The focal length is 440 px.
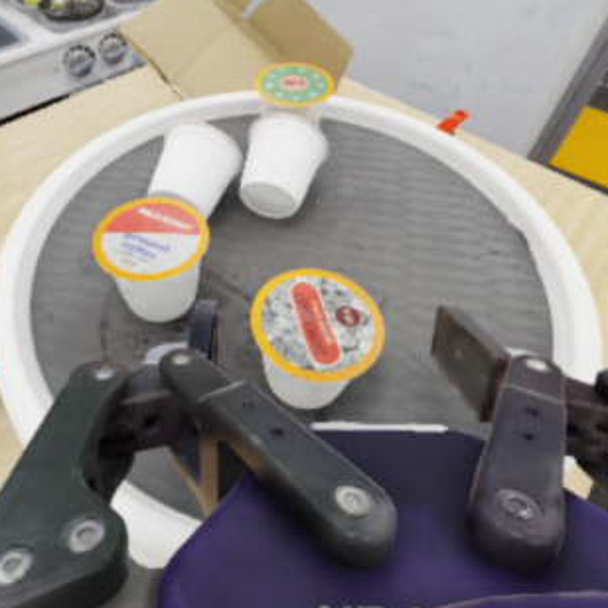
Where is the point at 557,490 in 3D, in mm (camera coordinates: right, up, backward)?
(38, -28, -82)

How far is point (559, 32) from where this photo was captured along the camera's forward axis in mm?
936

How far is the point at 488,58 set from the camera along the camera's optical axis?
40.29 inches

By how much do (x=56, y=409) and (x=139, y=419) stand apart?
0.071ft

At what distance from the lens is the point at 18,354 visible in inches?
7.11

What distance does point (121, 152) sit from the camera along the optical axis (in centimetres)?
27.2

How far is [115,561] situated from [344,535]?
33 millimetres

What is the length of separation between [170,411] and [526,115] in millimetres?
1215

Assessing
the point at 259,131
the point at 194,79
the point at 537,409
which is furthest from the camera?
the point at 194,79

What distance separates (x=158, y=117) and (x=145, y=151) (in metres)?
0.027

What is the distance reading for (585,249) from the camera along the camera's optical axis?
1.754 feet

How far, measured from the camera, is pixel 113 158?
0.268 m

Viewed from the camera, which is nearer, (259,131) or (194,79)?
(259,131)

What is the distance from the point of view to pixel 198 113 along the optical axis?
0.298 m

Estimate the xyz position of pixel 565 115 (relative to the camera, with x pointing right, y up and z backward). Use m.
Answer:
(0.549, 0.432, -1.018)

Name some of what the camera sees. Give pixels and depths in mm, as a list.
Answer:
- white container [306, 364]: 163 mm

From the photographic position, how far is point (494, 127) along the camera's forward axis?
1136 mm
